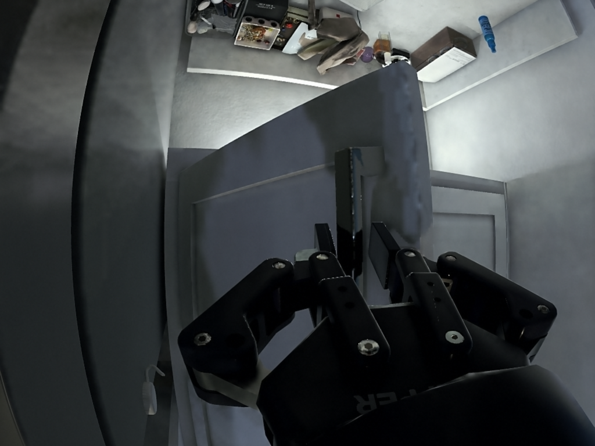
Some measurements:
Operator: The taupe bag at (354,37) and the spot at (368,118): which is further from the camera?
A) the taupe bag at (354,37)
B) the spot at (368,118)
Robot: A)
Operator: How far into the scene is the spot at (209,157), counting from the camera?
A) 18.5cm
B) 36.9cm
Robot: B)
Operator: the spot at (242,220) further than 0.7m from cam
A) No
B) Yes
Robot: A)
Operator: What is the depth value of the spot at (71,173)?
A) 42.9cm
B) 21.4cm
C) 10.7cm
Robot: C)
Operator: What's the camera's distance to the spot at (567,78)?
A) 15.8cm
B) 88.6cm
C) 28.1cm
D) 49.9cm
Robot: D)
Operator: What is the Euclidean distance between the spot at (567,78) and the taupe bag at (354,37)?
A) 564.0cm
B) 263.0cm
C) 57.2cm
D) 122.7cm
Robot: C)
